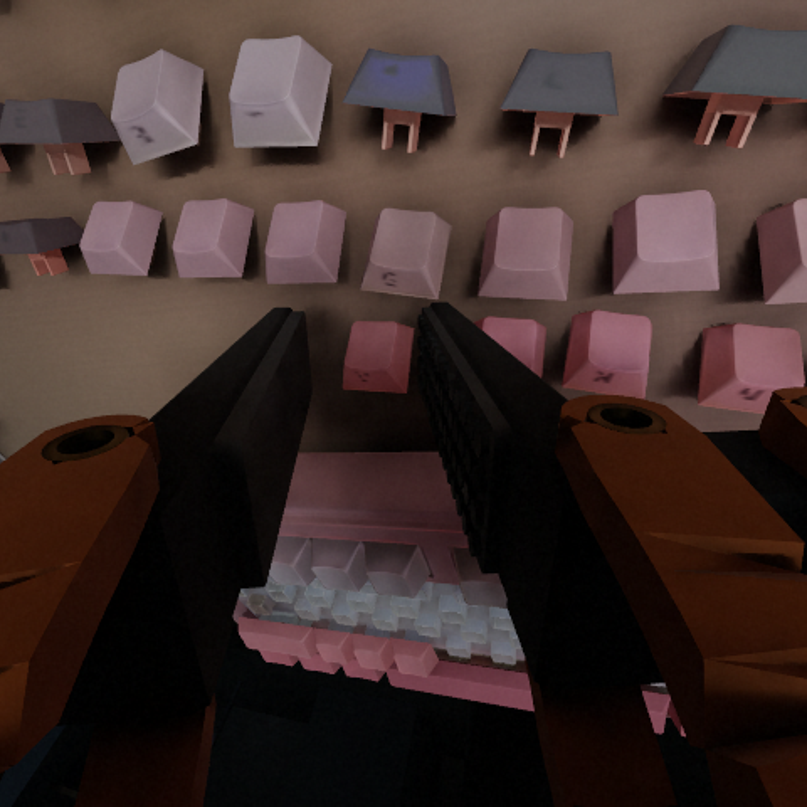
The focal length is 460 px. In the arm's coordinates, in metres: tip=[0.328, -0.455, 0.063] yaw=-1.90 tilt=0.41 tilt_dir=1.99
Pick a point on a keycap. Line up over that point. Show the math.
Keycap: pixel (9, 239)
Going straight down, the gripper lands at: (387, 306)
Error right in the image ≈ -0.099 m
Error up in the image ≈ 0.016 m
Image right, in the arm's axes = (cos(yaw), sin(yaw)) = (cos(-1.90), sin(-1.90)) = (-0.323, -0.946)
Image up, in the arm's axes = (-sin(yaw), cos(yaw)) = (0.946, -0.323)
Move = error right × image right + error up × image up = -0.099 × (-0.323, -0.946) + 0.016 × (0.946, -0.323) = (0.047, 0.088) m
Goal = tip + move = (0.328, -0.455) + (0.047, 0.088) = (0.375, -0.367) m
Length of the move = √(0.047² + 0.088²) = 0.100 m
Lined up already (within 0.02 m)? 0.100 ≥ 0.02, so no
